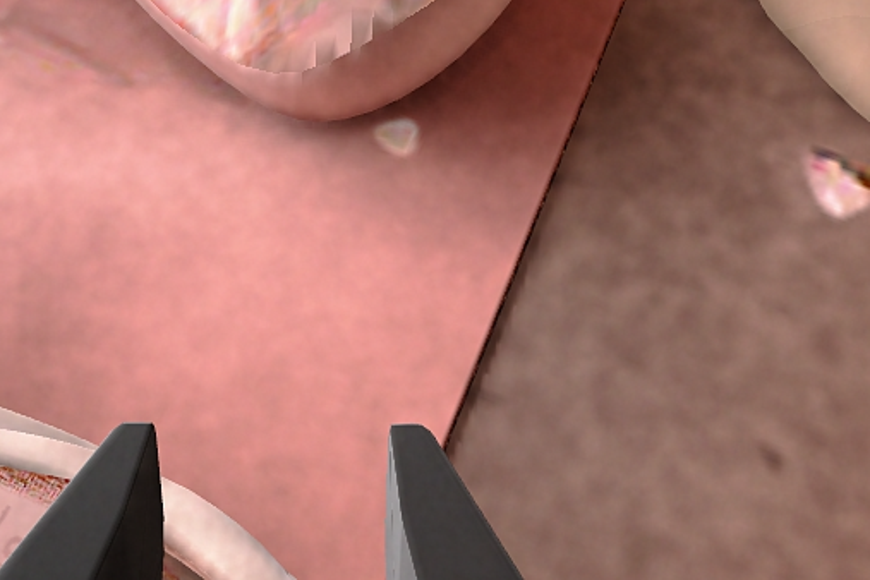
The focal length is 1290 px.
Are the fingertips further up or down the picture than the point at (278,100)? down
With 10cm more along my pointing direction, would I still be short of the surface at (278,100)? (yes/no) yes
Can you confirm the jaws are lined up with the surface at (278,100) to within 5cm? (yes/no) no
